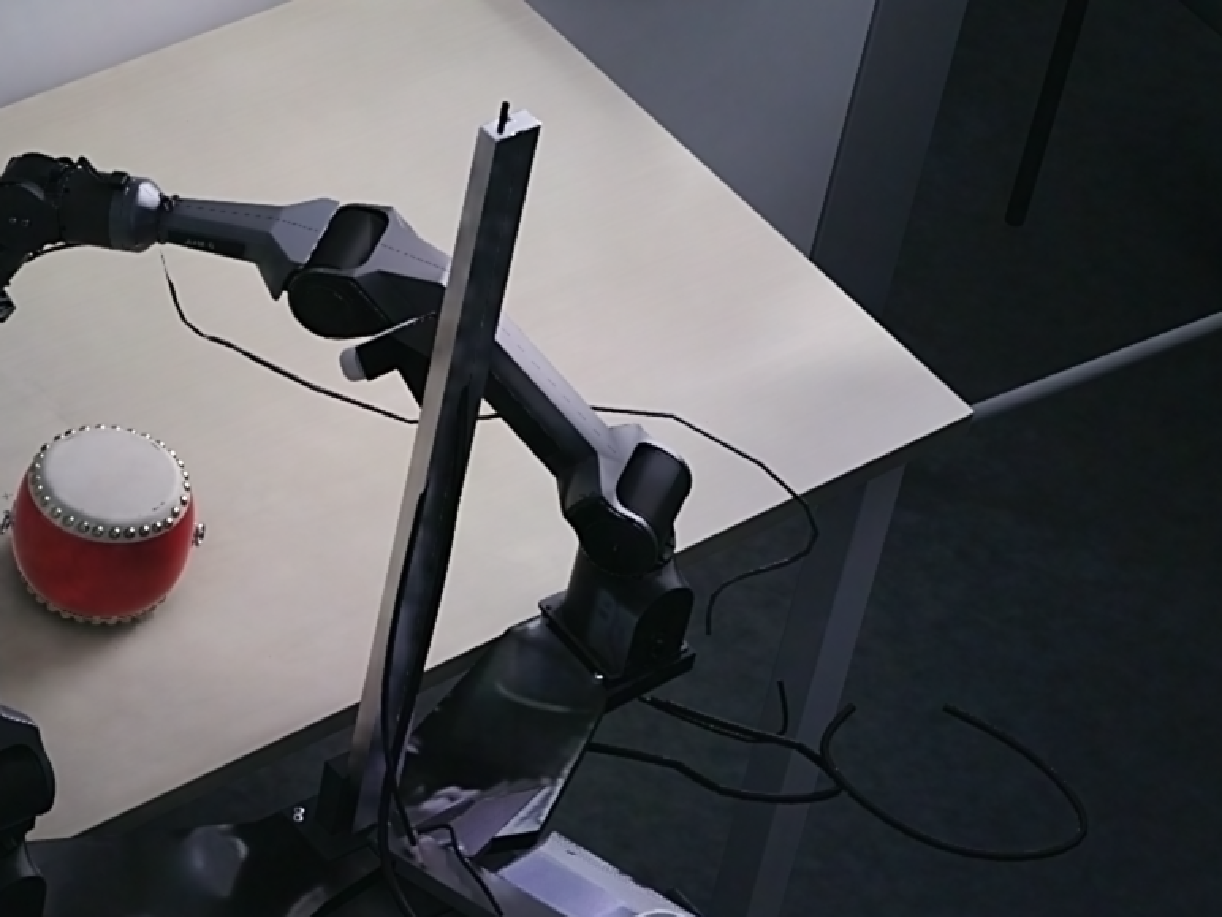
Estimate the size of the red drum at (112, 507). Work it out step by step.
Actual span ≈ 15.1 cm
Endpoints: (49, 608), (155, 440)
Apparent span = √((155 − 49)² + (608 − 440)²) = 199 px
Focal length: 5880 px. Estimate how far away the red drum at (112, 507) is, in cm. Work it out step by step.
Distance = focal length × actual span ÷ apparent span = 5880 × 15.1 ÷ 199 = 446.2 cm
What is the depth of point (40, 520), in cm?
442.8
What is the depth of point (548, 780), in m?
4.406
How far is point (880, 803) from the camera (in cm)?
553.6
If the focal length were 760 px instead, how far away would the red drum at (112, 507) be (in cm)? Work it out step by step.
Distance = focal length × actual span ÷ apparent span = 760 × 15.1 ÷ 199 = 57.7 cm
